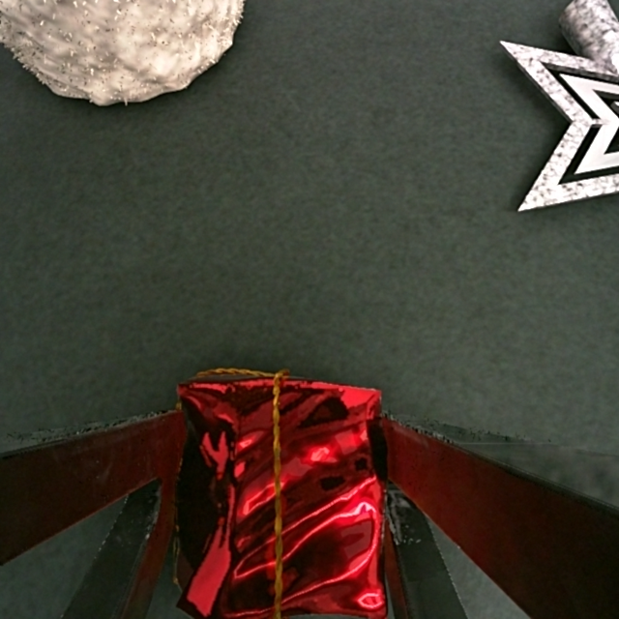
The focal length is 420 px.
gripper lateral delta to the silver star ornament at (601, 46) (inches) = right 4
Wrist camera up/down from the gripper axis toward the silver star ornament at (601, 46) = up
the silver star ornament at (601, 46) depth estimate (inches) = 5
